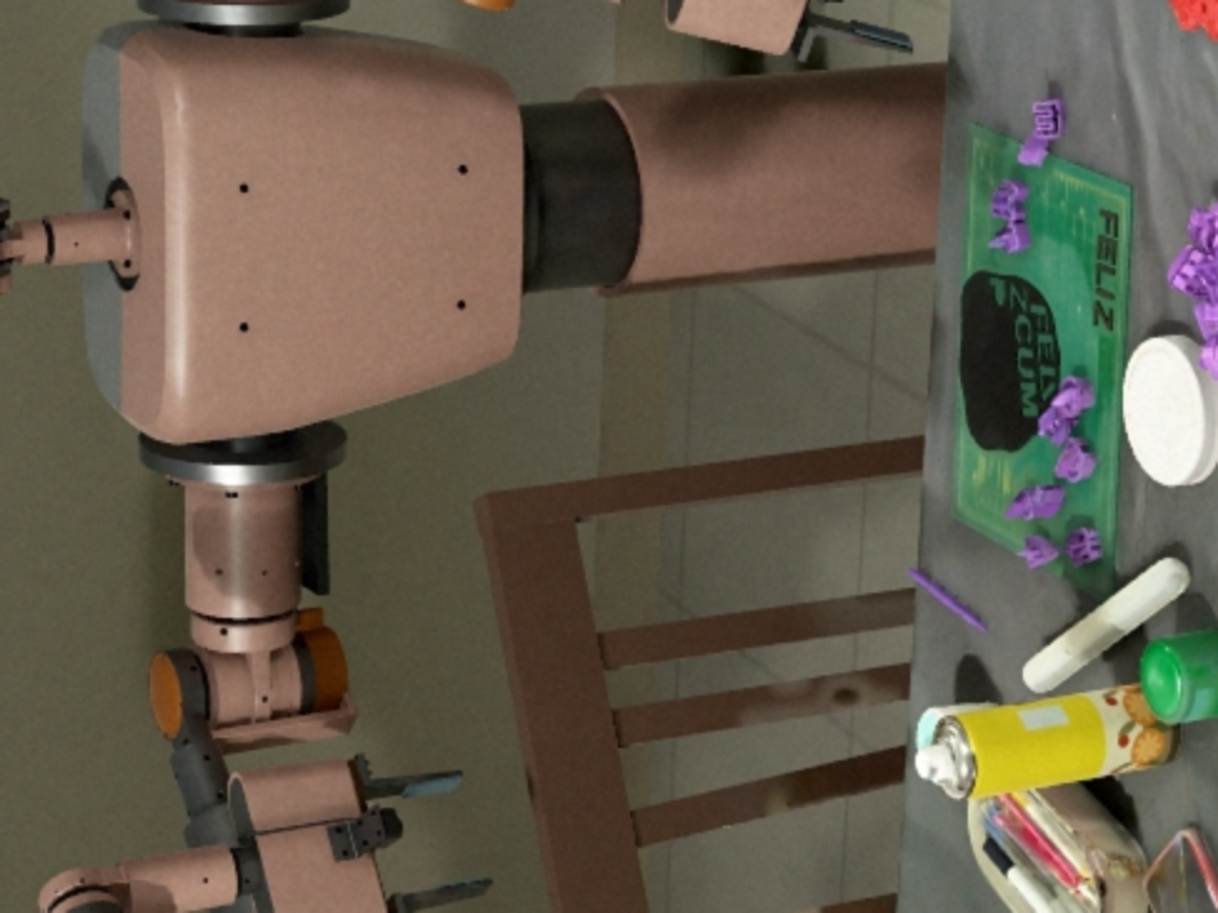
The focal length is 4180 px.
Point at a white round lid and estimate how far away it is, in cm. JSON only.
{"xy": [1174, 438], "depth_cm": 281.4}
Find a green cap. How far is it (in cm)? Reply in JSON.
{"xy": [1196, 661], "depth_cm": 278.9}
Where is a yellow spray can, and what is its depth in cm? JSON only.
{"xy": [1114, 741], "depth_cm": 283.5}
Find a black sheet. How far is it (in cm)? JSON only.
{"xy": [994, 321], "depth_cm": 303.6}
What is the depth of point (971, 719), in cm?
279.9
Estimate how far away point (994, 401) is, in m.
3.045
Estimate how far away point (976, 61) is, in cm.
303.6
